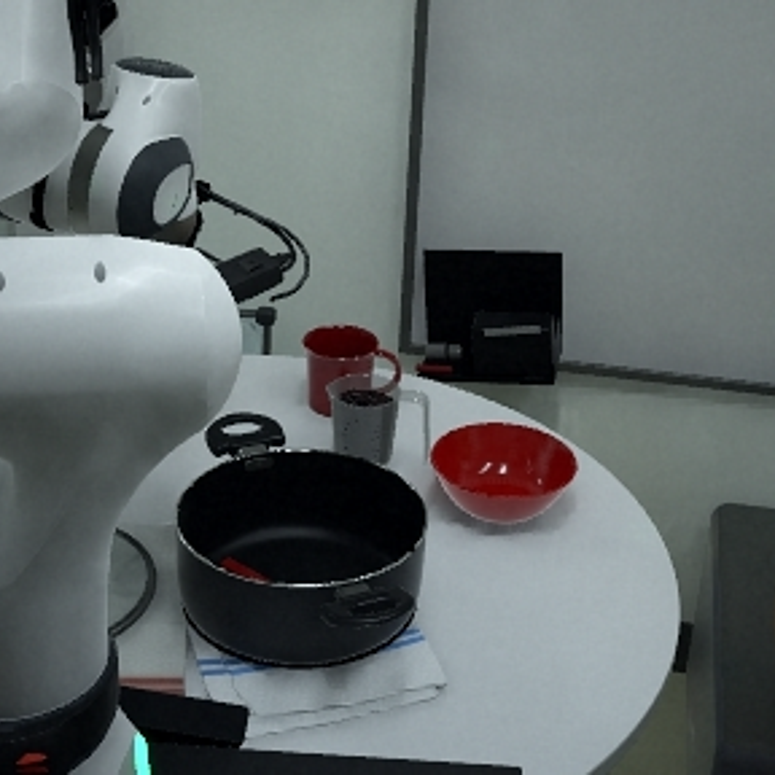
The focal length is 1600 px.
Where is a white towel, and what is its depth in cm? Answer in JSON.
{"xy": [388, 679], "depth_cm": 147.7}
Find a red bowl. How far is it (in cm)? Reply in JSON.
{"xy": [515, 483], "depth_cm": 179.8}
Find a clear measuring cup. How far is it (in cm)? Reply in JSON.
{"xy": [375, 429], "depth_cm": 178.3}
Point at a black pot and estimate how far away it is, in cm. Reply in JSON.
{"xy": [310, 539], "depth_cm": 166.4}
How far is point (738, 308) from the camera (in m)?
2.373
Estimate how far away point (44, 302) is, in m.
0.761
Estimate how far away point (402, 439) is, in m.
1.883
